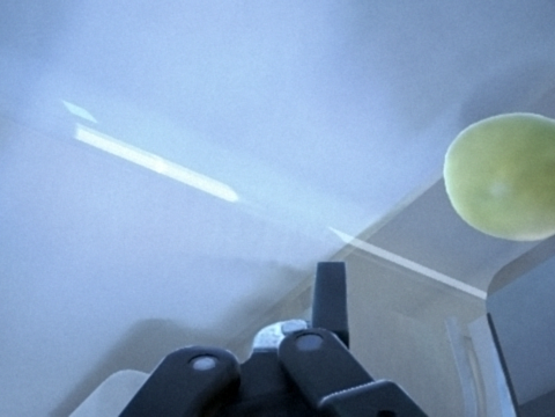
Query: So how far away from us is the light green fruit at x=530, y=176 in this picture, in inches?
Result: Approx. 6.8 inches
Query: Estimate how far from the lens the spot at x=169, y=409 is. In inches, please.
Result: Approx. 4.1 inches
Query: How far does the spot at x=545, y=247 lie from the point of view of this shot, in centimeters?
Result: Approx. 55.9 centimeters
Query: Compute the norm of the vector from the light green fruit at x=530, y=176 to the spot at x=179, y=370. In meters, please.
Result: Approx. 0.106 meters
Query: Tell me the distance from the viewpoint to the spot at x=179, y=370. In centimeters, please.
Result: Approx. 11.5 centimeters
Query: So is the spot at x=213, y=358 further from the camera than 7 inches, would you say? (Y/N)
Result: N
